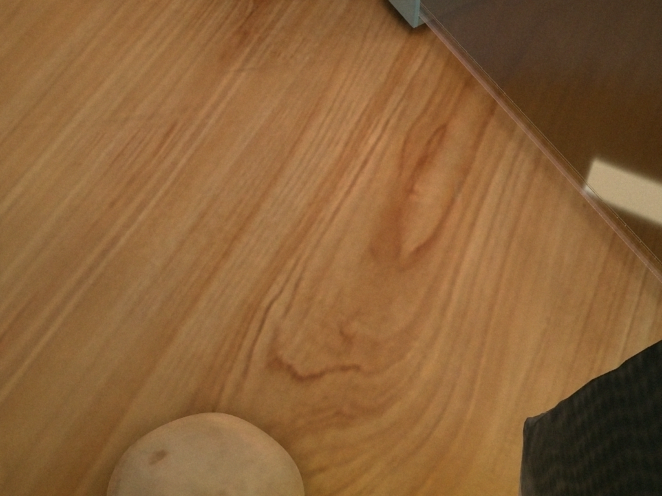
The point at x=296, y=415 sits 17 cm from the camera.
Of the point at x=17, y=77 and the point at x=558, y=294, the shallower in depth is the point at x=558, y=294.
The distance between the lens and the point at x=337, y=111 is 21 cm.
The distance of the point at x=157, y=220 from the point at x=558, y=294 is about 11 cm.
